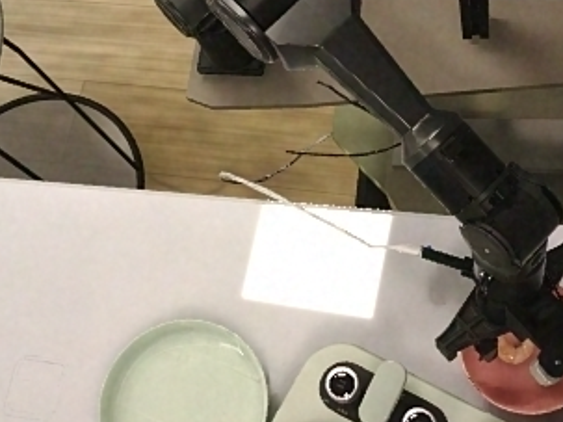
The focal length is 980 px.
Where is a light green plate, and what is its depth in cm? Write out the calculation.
Location: (207, 411)
Edge pixels: (98, 408), (267, 408)
Span in the image = 267 - 98 = 169 px
Physical span ≈ 17.7 cm
Distance from the camera = focal length × physical span / span in the image = 980 × 17.7 / 169 = 102.6 cm
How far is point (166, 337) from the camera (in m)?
1.046
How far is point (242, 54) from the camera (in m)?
1.098
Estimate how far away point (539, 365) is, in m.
0.815
